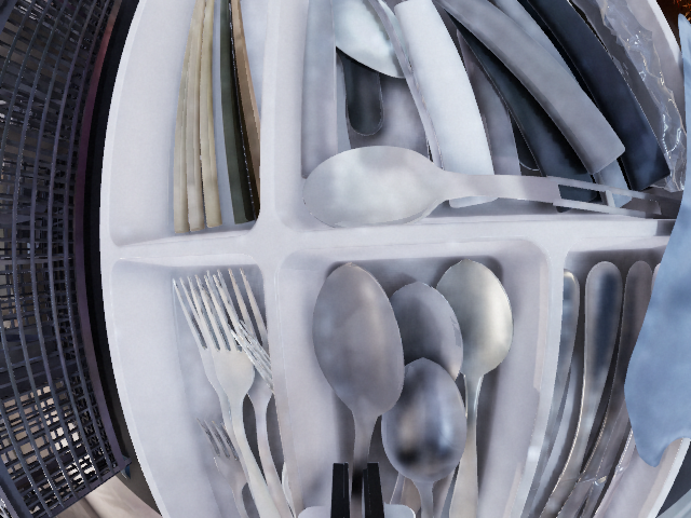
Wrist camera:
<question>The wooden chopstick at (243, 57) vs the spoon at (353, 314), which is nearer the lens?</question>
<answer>The spoon, I think.</answer>
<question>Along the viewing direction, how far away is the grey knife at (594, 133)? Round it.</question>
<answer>8 centimetres or so.</answer>
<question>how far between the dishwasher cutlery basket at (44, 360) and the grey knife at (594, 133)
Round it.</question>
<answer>They're about 31 centimetres apart.</answer>
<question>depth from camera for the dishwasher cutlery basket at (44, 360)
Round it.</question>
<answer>13 centimetres from the camera.</answer>
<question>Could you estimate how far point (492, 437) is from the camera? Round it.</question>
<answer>Roughly 12 centimetres from the viewpoint.</answer>
